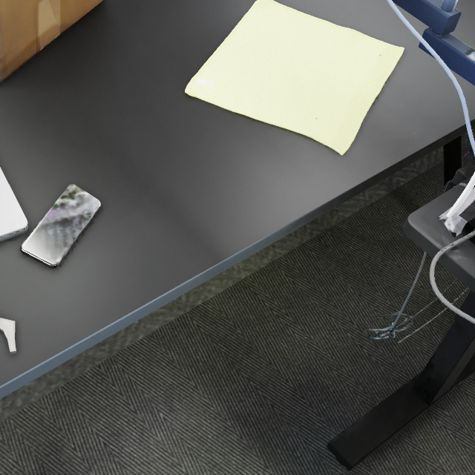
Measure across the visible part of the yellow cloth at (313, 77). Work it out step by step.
Actual size ≈ 30.9 cm
Edges: (222, 42), (373, 101)
Size in pixels = √((373 - 222)² + (101 - 42)²) = 162 px
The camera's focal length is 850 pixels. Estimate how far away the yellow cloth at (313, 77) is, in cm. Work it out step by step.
Depth = focal length × actual size / size in pixels = 850 × 30.9 / 162 = 162.1 cm
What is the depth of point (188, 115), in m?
1.492
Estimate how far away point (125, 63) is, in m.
1.567
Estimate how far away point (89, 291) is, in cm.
121.5
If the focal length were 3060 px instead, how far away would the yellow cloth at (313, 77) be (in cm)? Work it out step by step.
Depth = focal length × actual size / size in pixels = 3060 × 30.9 / 162 = 583.7 cm
